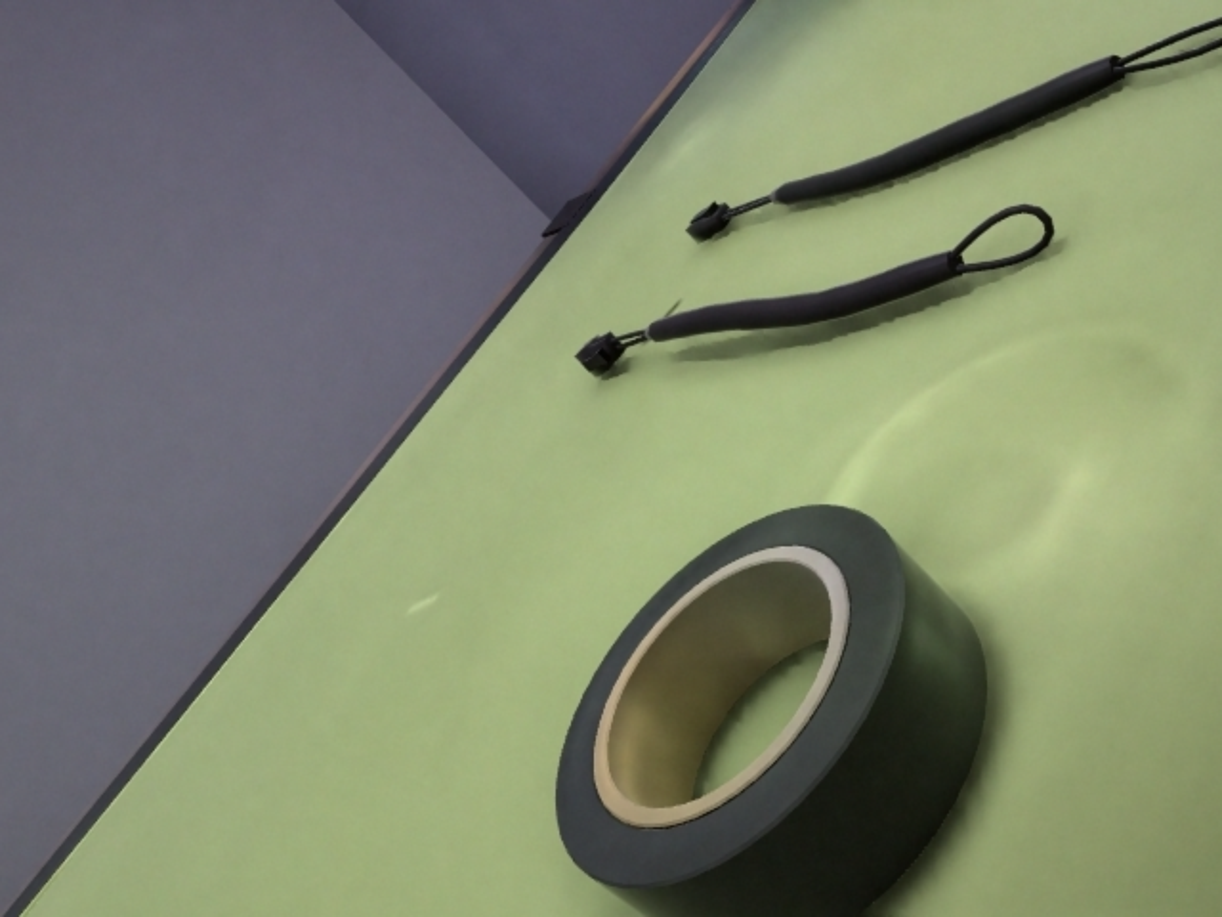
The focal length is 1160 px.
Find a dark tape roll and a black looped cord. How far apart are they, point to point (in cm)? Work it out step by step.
Dark tape roll: at (917, 730), depth ~ 12.7 cm
Black looped cord: at (749, 312), depth ~ 24.7 cm
Gap across the image ~ 6.1 cm
Depth gap = 24.7 - 12.7 = 12.0 cm
Total distance = sqrt(gap across the image**2 + depth gap**2) = sqrt(6.1**2 + 12.0**2) = 13.5 cm
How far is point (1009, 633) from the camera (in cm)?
14.2
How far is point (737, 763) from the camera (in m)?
0.163
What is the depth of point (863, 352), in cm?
22.0
